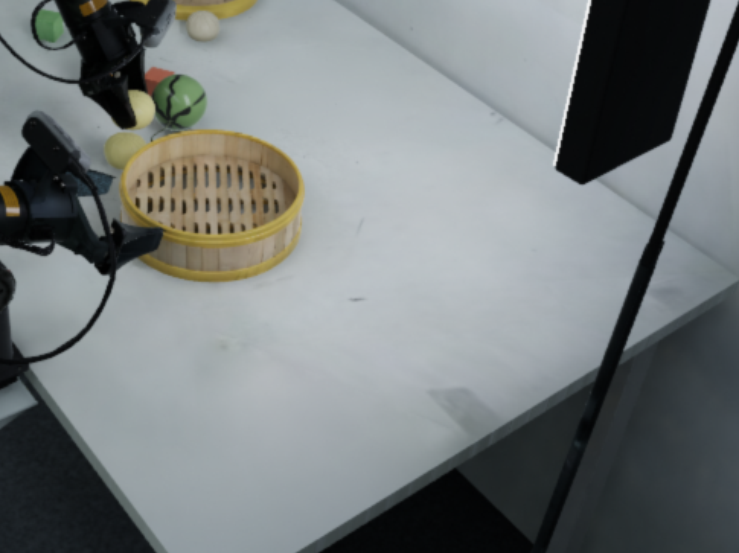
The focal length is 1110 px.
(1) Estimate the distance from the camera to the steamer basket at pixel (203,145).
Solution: 4.7 feet
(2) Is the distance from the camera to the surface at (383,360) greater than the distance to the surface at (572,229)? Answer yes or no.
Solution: no
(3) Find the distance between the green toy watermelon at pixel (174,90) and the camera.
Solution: 4.8 feet
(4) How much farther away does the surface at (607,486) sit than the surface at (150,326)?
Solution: 1.8 feet
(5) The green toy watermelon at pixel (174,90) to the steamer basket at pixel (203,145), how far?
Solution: 0.3 feet
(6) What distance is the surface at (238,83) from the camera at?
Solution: 5.3 feet
